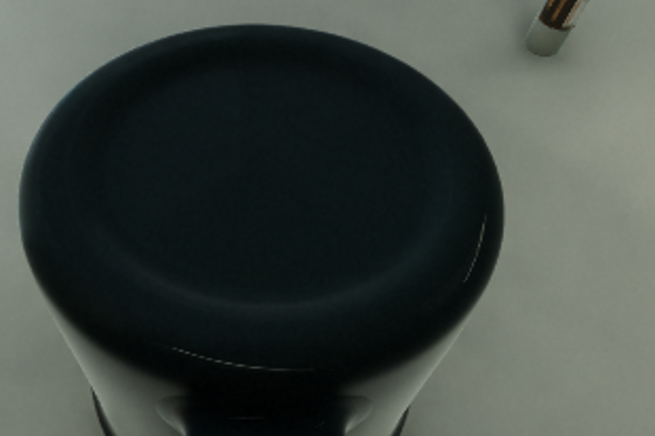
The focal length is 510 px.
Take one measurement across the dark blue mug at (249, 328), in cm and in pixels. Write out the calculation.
Actual size ~ 8.2 cm
Opposite edges: (92, 395), (504, 221)
Size in pixels = sqrt((504 - 92)**2 + (395 - 221)**2) = 447 px
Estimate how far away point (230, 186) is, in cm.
9.7
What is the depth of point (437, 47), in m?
0.266
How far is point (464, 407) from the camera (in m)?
0.171
